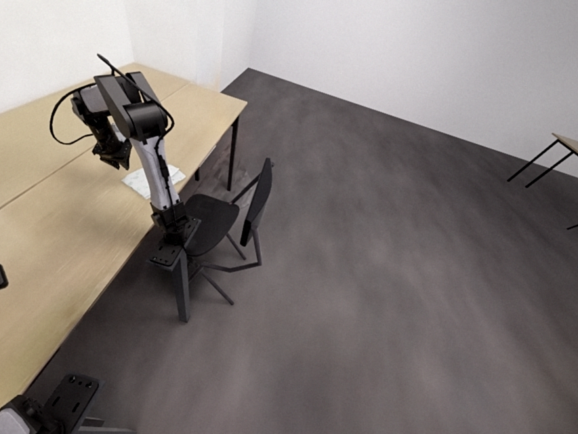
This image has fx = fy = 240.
extra camera distance pixel x=220, y=202 compared to pixel x=71, y=432 (centimeters) = 89
sensor-to-chair at x=214, y=232 distance (centimeters) = 114
pixel x=89, y=106 depth (from camera) (centimeters) = 55
depth reading for pixel x=80, y=378 (centimeters) = 44
